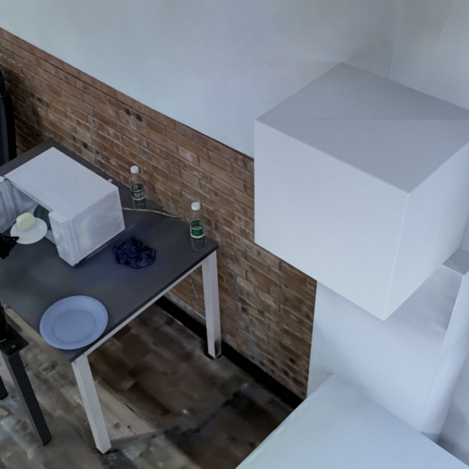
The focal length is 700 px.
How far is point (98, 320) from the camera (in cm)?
274.3
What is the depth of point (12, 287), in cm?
292.7
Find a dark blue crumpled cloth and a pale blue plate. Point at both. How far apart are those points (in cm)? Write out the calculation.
Dark blue crumpled cloth: pixel (135, 250), depth ≈ 297.6 cm
Pale blue plate: pixel (75, 322), depth ≈ 275.4 cm
Gap in the image plane ≈ 36.1 cm
Depth gap = 297.6 - 275.4 = 22.2 cm
Distance = √(gap in the image plane² + depth gap²) = √(36.1² + 22.2²) = 42.4 cm
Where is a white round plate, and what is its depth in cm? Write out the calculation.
Pixel: (33, 237)
Edge pixels: (13, 236), (46, 226)
Span in pixels = √((46 - 13)² + (236 - 226)²) = 34 px
Real span ≈ 14.6 cm
Depth = focal length × real span / span in pixels = 700 × 14.6 / 34 = 300.6 cm
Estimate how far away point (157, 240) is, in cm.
305.8
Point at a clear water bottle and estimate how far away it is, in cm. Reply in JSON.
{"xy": [141, 203], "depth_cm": 316.1}
